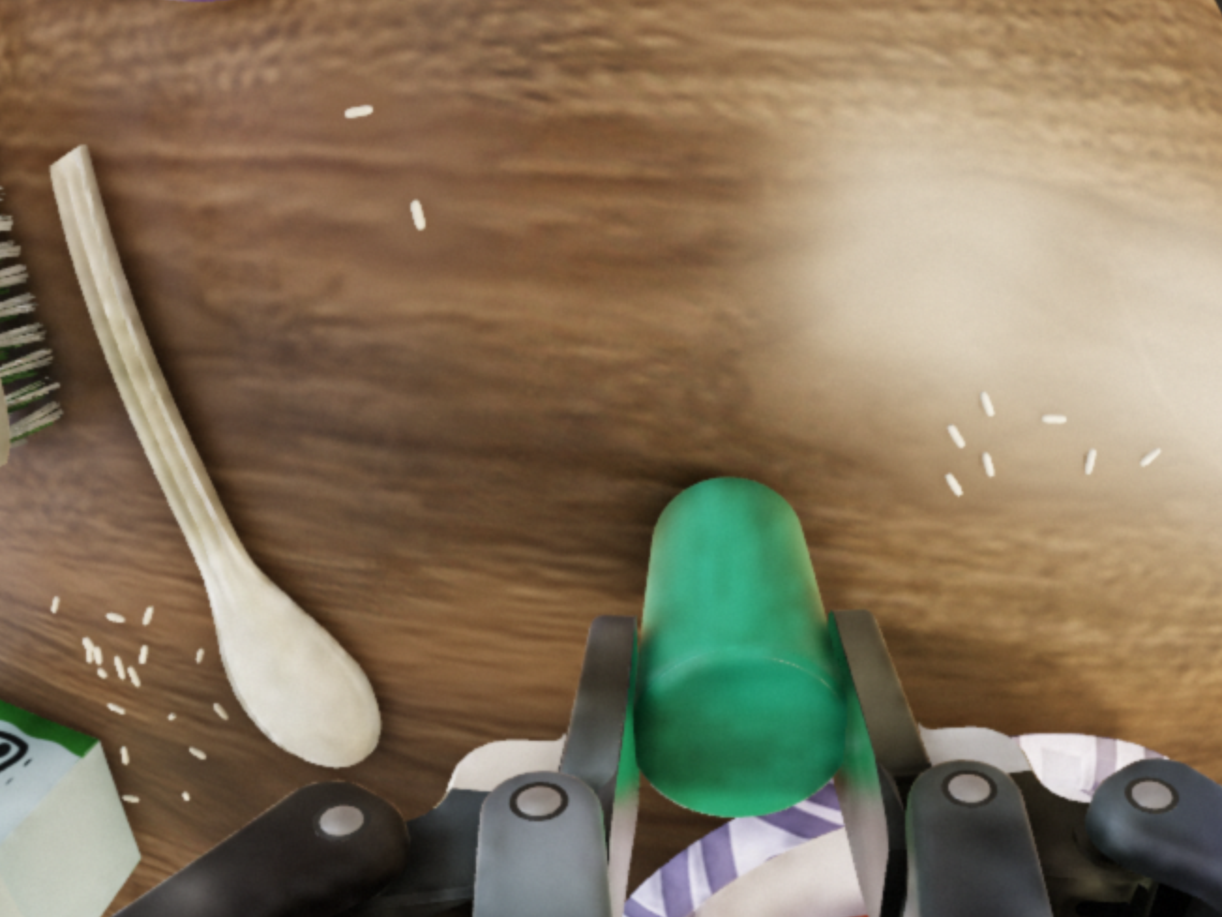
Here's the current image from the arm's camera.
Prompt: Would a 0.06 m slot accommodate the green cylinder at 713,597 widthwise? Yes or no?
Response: Yes

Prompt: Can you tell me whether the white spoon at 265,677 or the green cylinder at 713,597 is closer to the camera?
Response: green cylinder

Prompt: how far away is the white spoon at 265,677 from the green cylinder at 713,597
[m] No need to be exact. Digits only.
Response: 0.11

